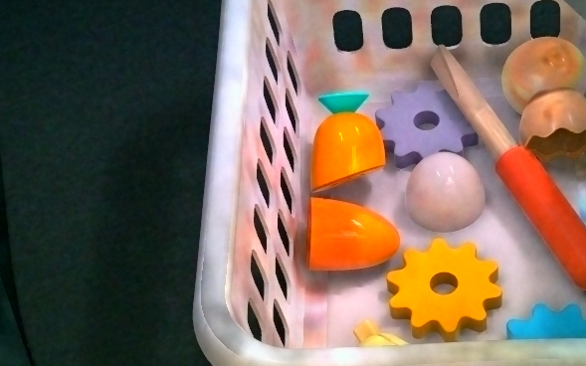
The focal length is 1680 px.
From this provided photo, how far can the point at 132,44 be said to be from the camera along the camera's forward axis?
909 millimetres

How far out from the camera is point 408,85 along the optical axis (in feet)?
2.807

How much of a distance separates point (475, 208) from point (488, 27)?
0.136 metres

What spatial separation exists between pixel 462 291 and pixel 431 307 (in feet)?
0.053

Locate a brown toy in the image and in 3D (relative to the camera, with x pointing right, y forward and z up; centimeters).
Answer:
(527,74), at (11.2, 80.3, 5.2)

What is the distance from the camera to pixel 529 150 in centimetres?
79.4

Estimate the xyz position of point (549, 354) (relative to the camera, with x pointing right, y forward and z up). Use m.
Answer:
(0.094, 0.615, -0.063)

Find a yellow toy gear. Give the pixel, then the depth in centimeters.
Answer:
[439,271], 76.8 centimeters

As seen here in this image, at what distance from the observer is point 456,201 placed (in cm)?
78.3

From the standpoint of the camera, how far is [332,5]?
82.9 centimetres

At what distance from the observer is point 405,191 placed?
813mm

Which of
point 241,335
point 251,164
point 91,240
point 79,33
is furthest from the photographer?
point 79,33

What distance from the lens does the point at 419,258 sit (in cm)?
77.4

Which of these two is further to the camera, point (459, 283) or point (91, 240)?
point (91, 240)

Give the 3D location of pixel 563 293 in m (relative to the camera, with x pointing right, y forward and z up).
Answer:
(0.123, 0.765, -0.050)

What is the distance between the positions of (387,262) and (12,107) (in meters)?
0.229

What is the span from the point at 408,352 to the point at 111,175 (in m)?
0.272

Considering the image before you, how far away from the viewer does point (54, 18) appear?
92.9 cm

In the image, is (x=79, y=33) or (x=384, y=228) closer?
(x=384, y=228)

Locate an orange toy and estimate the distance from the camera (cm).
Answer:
[375, 239], 76.8 cm
